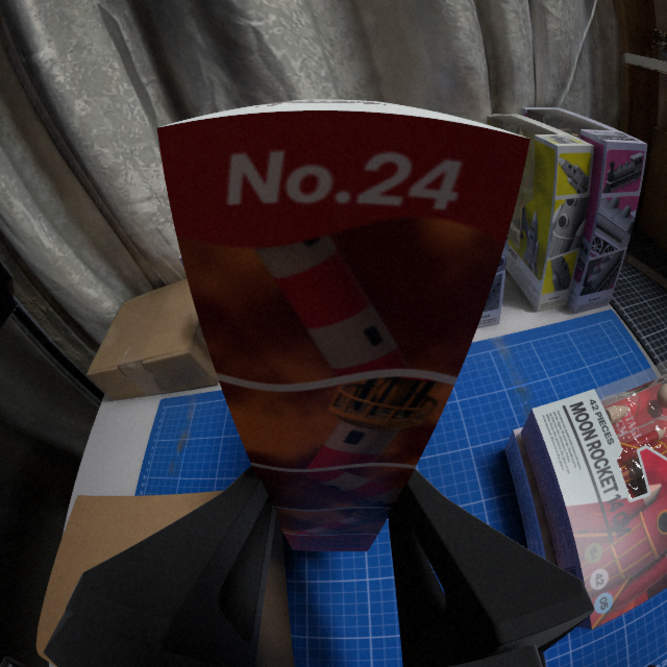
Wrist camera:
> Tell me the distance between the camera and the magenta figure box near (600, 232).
0.238 m
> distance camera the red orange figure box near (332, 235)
0.035 m
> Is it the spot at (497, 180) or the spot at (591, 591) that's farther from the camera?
the spot at (591, 591)
